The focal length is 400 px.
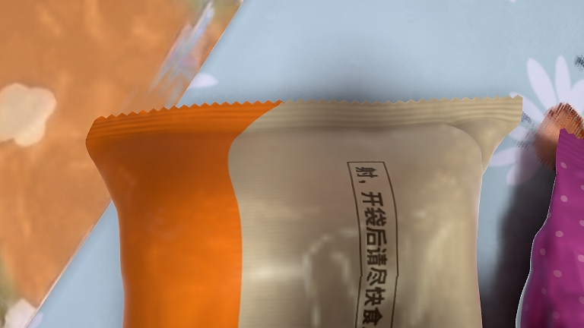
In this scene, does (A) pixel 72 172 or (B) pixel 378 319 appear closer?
(B) pixel 378 319

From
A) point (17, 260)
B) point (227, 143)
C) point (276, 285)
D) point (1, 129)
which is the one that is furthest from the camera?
point (1, 129)

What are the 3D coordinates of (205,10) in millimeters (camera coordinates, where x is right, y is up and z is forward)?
(-65, 115, 302)

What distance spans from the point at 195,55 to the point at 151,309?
0.845 ft

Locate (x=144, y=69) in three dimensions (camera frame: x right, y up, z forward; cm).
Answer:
(-11.0, 7.1, 30.3)

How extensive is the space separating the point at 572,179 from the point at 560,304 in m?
0.032

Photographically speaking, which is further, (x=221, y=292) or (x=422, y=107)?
(x=422, y=107)

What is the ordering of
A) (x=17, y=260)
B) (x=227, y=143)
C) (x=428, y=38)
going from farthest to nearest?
(x=17, y=260), (x=428, y=38), (x=227, y=143)

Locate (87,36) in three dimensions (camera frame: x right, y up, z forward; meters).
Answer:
(-0.156, 0.097, 0.307)

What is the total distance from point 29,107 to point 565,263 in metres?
0.339

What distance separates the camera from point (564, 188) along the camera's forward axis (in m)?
0.102

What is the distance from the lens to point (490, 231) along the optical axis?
126 millimetres

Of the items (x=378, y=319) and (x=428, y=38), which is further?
(x=428, y=38)

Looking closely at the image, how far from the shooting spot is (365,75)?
13.0cm

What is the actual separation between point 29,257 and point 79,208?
4.4 cm

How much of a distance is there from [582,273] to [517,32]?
0.261ft

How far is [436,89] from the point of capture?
0.427ft

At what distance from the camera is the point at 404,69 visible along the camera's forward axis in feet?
0.429

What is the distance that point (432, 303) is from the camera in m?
0.072

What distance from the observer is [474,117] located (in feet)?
0.320

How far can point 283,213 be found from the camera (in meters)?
0.073

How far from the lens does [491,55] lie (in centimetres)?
13.2

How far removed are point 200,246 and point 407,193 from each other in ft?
0.127
